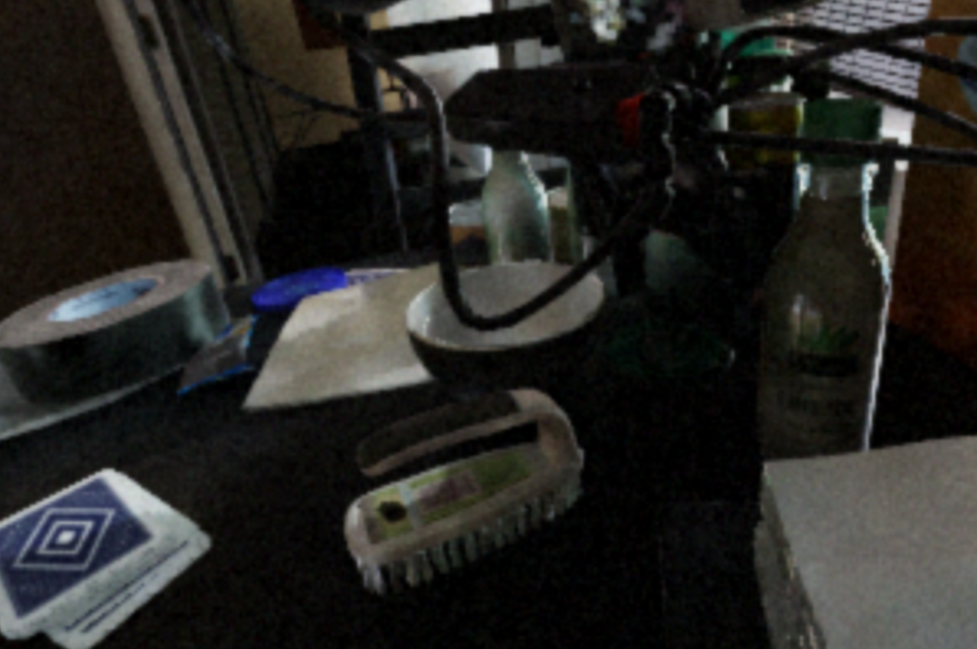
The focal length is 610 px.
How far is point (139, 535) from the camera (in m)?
0.287
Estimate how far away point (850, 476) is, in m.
0.169
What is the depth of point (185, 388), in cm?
41.9
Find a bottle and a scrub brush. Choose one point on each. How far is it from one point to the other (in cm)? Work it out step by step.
Bottle: pixel (831, 257), depth ≈ 23.7 cm
Scrub brush: pixel (499, 473), depth ≈ 26.8 cm
Offset across the image ≈ 15.8 cm
Depth offset = 26.8 − 23.7 = 3.1 cm
Distance = √(offset across the image² + depth offset²) = √(15.8² + 3.1²) = 16.1 cm
